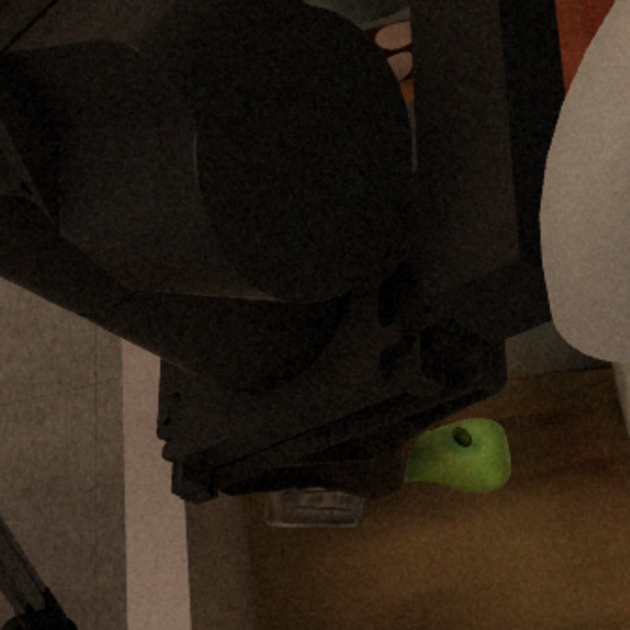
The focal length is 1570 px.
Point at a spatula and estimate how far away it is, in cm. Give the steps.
Location: (442, 457)
Opposite edges: (457, 421), (457, 489)
Size in pixels = 489 - 421 = 68 px
Physical size: about 2.1 cm
Distance from the camera = focal length * physical size / size in pixels = 1570 * 2.1 / 68 = 48.5 cm
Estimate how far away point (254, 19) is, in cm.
29.1
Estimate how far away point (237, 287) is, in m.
0.300
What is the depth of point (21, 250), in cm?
35.2
